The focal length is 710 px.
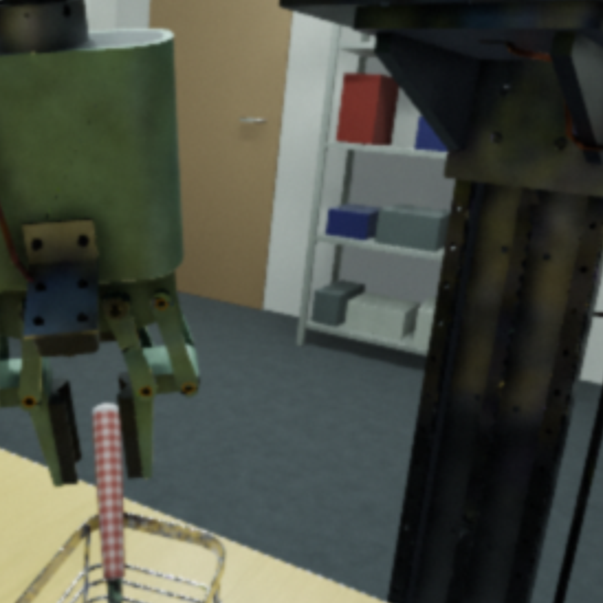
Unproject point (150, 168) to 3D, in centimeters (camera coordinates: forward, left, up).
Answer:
(26.4, 5.8, 5.1)

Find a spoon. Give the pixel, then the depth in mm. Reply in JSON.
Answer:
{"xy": [111, 452], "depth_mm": 367}

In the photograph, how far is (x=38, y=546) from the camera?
494 mm

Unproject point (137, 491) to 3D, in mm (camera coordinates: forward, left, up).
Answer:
(1959, 467, -531)

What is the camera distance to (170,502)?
1932mm

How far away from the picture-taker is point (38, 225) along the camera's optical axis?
0.261 meters

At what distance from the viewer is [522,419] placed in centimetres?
77.8

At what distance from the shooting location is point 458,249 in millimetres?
743

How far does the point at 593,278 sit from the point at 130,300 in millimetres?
518

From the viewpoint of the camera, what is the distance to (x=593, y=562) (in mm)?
1974

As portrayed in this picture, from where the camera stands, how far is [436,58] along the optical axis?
586 mm

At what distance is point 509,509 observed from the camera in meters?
0.802

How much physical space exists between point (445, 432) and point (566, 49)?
0.471m

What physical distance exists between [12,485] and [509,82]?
1.820ft
